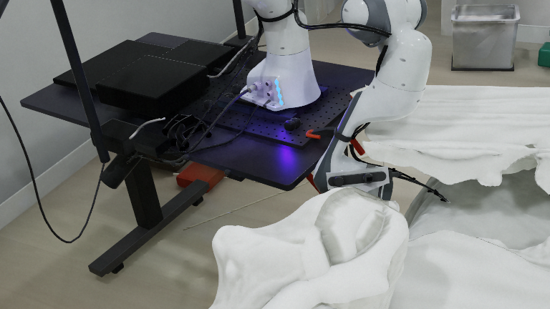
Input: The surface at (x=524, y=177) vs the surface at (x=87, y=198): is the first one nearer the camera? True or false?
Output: true
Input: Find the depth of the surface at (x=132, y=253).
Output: 8.0 feet
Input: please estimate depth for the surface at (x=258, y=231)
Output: 3.6 feet
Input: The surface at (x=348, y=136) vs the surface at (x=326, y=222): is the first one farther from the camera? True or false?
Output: true
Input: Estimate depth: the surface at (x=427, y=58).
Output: 4.4 feet
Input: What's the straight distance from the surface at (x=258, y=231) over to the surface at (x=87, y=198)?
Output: 6.4 feet
